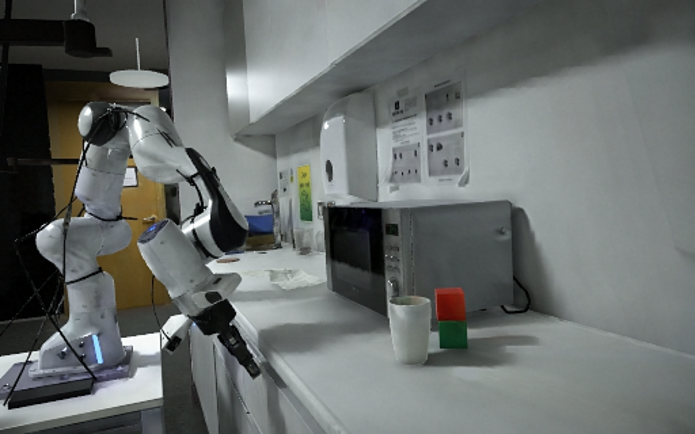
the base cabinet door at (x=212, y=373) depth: 184.9 cm.
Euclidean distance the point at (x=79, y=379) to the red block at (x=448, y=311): 92.0 cm.
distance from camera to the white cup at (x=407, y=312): 76.0 cm.
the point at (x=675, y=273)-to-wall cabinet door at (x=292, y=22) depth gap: 79.3 cm.
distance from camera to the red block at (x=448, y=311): 84.4 cm.
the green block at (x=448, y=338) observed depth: 84.2 cm.
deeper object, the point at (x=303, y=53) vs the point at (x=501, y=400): The point at (x=303, y=53).
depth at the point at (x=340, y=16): 119.1 cm.
